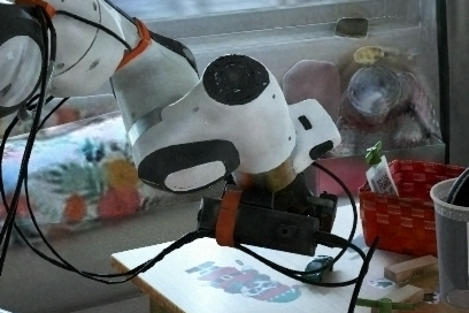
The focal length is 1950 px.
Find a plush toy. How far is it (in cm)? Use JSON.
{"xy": [368, 84], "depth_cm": 386.7}
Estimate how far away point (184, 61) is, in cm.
217.3
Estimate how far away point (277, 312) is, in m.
2.364
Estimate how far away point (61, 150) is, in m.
3.616
